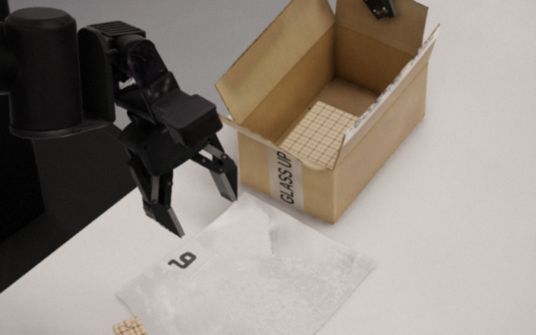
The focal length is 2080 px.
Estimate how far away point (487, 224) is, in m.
2.53
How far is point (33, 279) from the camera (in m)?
2.50
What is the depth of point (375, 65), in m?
2.64
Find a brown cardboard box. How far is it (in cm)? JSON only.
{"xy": [323, 70], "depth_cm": 266.8}
